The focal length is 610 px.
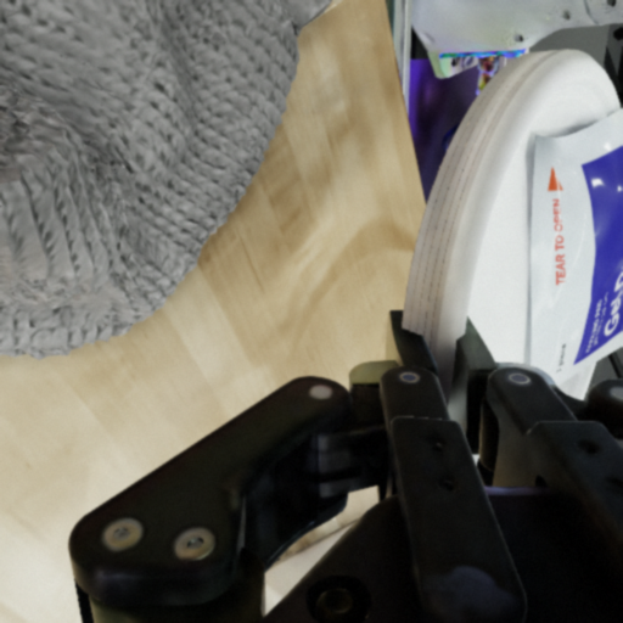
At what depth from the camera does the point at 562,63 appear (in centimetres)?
16.7

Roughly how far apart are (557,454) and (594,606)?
0.075 ft

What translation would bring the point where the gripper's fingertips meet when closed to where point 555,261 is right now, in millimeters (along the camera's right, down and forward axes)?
(55, -27, 45)

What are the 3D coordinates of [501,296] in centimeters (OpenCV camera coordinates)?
(6.3, -0.5, 20.3)

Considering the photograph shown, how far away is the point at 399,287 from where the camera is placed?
0.424 metres

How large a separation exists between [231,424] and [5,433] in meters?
0.172

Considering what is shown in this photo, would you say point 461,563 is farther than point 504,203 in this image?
No

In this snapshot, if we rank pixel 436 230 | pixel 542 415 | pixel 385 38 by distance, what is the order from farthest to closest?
1. pixel 385 38
2. pixel 436 230
3. pixel 542 415

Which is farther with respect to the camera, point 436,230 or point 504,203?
point 504,203

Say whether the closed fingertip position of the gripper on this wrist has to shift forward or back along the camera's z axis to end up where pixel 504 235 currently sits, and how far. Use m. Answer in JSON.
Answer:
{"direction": "forward", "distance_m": 0.025}

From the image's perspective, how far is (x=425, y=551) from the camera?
73 millimetres

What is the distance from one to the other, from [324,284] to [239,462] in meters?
0.269

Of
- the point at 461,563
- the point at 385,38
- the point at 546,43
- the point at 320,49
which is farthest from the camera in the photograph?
the point at 546,43

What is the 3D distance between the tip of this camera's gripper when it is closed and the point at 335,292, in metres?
0.204

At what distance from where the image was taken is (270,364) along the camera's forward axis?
34.4 cm

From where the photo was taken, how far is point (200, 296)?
0.964 ft

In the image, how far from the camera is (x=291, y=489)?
119 millimetres

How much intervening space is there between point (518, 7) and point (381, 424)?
1.505 ft

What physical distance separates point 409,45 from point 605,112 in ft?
1.090

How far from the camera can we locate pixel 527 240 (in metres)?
0.211

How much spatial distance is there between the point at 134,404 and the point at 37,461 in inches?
1.86

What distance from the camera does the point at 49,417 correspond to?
0.823 feet

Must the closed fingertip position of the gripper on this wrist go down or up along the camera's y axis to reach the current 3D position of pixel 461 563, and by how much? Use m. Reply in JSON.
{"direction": "down", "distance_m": 0.020}

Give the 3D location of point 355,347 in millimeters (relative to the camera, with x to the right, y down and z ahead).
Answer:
(29, 24, 402)

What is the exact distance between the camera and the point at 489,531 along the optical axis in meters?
0.077

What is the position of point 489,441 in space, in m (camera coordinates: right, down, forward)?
(0.037, 0.027, 0.126)

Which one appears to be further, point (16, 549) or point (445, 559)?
point (16, 549)
